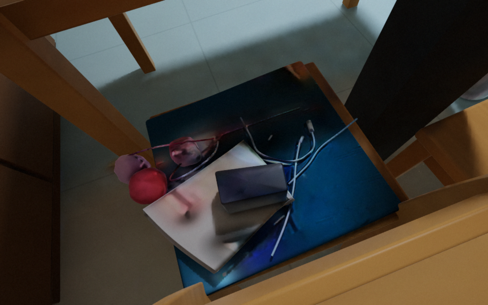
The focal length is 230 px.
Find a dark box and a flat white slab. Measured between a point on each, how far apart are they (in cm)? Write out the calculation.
Dark box: at (237, 185), depth ≈ 34.2 cm
Flat white slab: at (177, 218), depth ≈ 38.5 cm
Offset in the image plane ≈ 11.9 cm
Depth offset = 38.5 − 34.2 = 4.3 cm
Distance = √(offset in the image plane² + depth offset²) = √(11.9² + 4.3²) = 12.7 cm
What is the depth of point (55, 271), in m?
0.793
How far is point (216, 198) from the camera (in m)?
0.394
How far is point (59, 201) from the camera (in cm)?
92.4
